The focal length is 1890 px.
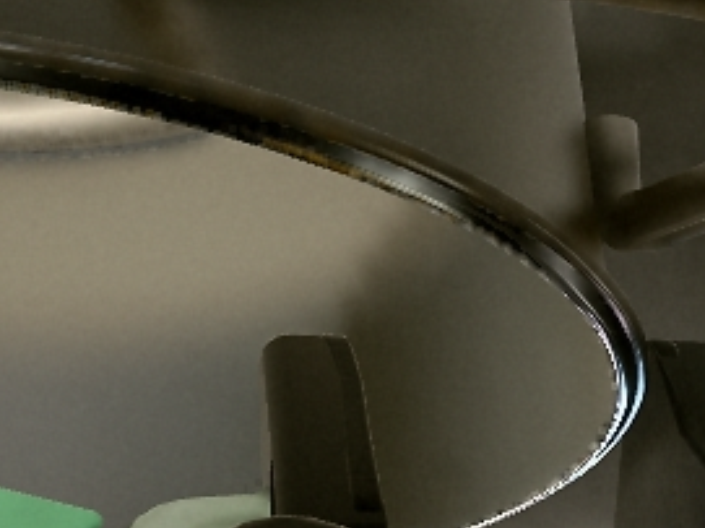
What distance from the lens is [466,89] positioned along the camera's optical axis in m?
0.126

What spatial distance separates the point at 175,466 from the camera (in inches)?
8.49

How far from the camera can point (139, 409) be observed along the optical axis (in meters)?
0.219

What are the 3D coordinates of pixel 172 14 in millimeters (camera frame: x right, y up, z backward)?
(-10, 15, -110)

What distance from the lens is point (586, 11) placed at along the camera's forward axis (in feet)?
0.683

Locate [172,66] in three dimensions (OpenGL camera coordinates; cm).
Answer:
(-1.0, 1.1, -10.6)

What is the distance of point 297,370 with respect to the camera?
0.512ft

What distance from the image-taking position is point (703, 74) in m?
0.196

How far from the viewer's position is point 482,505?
18.6 centimetres

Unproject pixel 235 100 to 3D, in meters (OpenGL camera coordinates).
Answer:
(-0.007, 0.009, -0.108)

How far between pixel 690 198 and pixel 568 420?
0.125 ft

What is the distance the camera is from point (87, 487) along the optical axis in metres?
0.218

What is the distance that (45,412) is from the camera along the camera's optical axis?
0.221 meters
